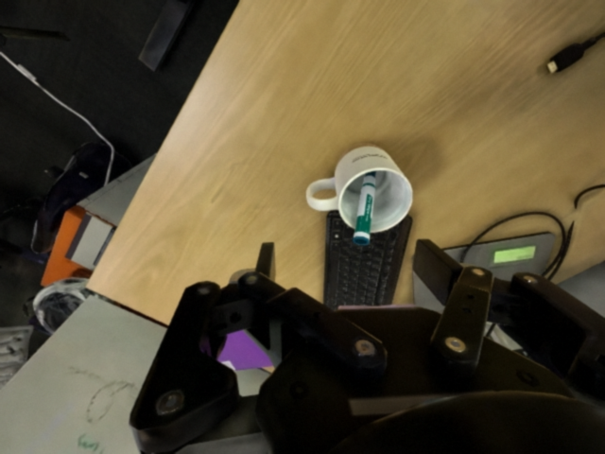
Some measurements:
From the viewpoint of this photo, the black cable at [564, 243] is 469 millimetres away.
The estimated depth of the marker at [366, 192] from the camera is 344 millimetres.
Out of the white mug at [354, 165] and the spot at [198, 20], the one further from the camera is the spot at [198, 20].
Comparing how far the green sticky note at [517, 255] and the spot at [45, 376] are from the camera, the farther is the spot at [45, 376].
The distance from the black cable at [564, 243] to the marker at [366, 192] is 410 millimetres.
